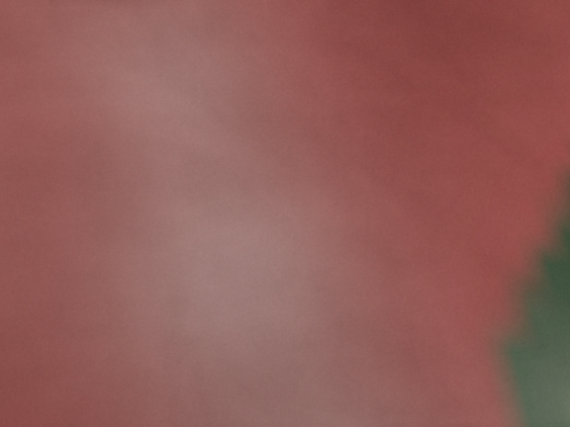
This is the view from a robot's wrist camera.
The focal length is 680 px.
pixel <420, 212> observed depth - 4.0 in
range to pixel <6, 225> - 4.2 in
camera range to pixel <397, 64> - 4.6 in
